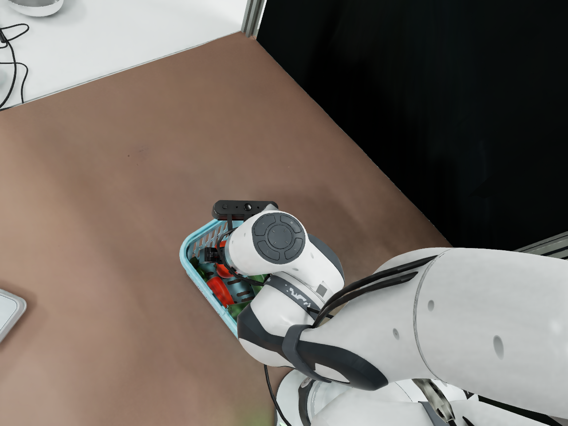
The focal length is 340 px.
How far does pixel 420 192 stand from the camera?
1068mm

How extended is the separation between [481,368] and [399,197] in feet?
3.08

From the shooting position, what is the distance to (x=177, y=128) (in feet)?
3.14

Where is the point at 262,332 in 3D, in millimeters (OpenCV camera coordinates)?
(-27, 149, 423)

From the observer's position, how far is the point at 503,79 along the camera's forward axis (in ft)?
2.52

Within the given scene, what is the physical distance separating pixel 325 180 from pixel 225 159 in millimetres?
311

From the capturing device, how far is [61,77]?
2.994 feet

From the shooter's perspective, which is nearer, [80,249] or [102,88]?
[80,249]

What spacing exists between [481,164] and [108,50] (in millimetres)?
1102

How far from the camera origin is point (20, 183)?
2.514ft

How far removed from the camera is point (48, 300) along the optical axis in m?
0.69

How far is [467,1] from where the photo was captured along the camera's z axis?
0.73 m

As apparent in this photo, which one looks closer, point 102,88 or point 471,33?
point 471,33

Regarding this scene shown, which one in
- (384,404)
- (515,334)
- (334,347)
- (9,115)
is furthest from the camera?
(9,115)

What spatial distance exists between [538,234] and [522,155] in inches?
8.95

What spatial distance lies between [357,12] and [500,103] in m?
0.44

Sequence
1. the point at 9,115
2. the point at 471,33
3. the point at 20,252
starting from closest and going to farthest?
1. the point at 20,252
2. the point at 471,33
3. the point at 9,115

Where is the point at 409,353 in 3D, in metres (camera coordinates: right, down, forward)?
(0.099, 0.111, 0.266)

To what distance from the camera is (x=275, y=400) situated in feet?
1.93

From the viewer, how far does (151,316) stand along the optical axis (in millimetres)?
734

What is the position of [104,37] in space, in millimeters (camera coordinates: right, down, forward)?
(-540, -527, 1013)

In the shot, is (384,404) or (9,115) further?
(9,115)

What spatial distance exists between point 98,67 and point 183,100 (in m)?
0.25
